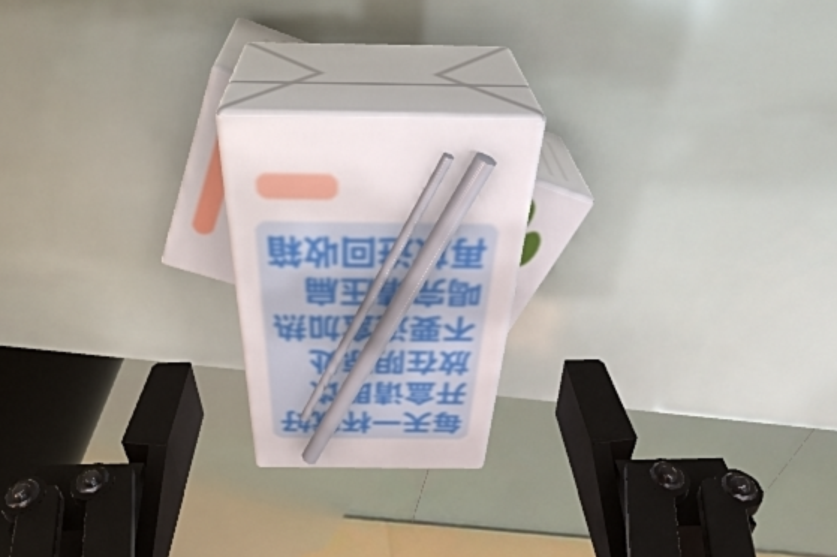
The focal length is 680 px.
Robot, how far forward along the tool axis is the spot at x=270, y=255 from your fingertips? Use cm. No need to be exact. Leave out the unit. 2
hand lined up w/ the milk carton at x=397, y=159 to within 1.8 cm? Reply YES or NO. NO
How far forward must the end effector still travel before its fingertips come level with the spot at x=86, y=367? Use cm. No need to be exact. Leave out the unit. 23
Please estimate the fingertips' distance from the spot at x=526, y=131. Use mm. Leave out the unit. 57
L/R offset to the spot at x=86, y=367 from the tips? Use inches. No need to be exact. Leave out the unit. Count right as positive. -7
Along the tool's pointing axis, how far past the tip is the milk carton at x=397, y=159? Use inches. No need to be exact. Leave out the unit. 1
